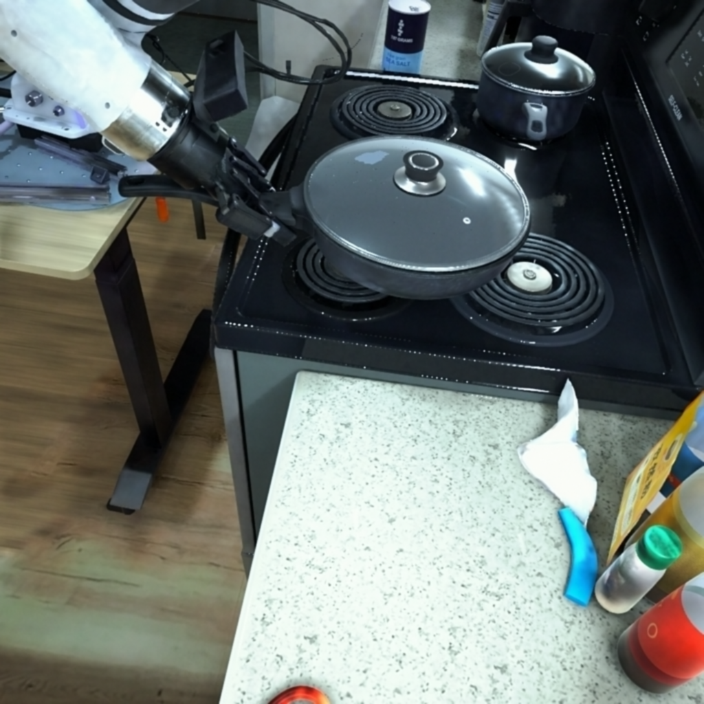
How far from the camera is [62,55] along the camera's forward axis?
0.532m

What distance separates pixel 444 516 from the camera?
661mm

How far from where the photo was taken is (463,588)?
611mm

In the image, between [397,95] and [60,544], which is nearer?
[397,95]

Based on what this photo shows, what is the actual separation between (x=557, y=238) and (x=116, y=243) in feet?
2.522

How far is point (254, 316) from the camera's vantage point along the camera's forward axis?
30.42 inches

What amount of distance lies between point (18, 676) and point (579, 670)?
1.225m

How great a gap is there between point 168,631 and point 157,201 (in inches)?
36.61

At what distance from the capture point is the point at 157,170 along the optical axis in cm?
114.9

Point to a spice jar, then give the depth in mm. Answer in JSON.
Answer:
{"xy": [617, 597], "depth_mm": 581}

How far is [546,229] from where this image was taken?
0.937 meters

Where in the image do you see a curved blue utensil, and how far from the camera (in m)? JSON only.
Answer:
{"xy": [584, 548], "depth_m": 0.637}

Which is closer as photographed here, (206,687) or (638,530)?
(638,530)

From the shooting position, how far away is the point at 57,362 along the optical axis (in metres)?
1.879

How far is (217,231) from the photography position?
7.733 ft

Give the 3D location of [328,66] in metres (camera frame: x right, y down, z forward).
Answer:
(-0.047, -0.568, 1.254)

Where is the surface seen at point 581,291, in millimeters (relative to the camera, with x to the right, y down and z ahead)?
(300, -79, 823)

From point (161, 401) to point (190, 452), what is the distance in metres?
0.224

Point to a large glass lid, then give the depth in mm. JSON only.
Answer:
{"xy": [392, 205], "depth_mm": 697}

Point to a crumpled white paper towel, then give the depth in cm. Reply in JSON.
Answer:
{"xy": [542, 463], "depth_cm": 68.7}

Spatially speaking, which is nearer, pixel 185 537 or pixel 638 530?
pixel 638 530

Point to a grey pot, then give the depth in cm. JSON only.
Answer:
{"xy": [509, 116], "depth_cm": 106.1}
